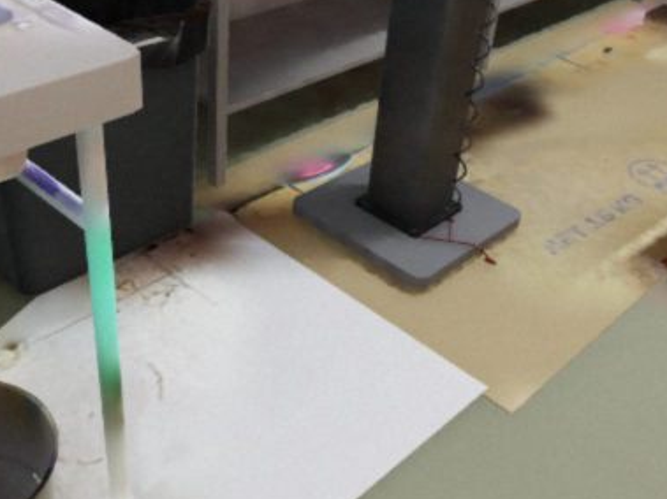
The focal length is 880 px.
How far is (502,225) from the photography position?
83.53 inches

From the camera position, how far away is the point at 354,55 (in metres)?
2.47

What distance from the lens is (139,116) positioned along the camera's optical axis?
70.74 inches

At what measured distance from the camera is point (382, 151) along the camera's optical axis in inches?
79.87

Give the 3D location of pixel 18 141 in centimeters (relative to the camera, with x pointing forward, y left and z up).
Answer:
(93.6, 33.6, 11.6)

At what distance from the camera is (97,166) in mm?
1053

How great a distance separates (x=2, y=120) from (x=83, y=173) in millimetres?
158

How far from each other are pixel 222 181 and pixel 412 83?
1.983 ft

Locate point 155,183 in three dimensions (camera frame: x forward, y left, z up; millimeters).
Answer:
(1929, 391, 146)

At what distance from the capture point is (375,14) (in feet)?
8.98

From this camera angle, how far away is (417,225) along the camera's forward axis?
6.775 feet

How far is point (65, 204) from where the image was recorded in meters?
1.13

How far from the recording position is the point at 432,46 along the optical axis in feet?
5.93

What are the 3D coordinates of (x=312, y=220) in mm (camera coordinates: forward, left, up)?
(2099, 50, 70)

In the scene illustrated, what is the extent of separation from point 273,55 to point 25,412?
133.1 cm
